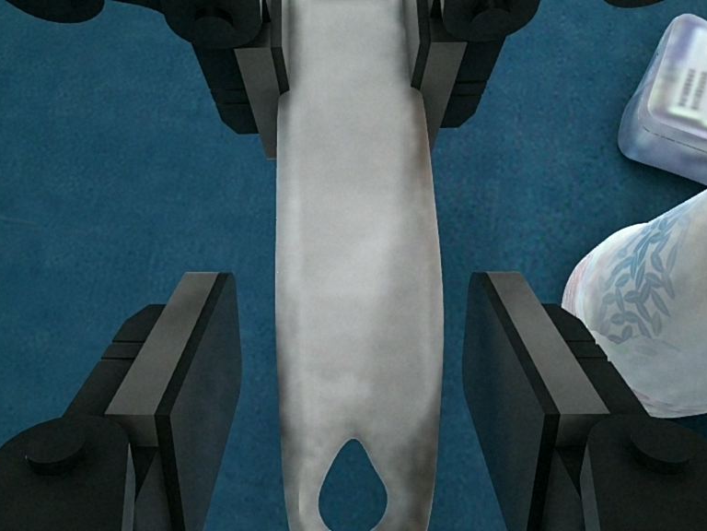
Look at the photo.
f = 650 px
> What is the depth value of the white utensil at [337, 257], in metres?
About 0.087 metres
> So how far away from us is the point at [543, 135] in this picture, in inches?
About 11.4 inches
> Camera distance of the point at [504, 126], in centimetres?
About 29.2 centimetres
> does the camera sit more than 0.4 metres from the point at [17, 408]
No
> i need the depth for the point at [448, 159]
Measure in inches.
About 11.3 inches
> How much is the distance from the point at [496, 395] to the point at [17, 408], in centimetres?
About 22.9 centimetres
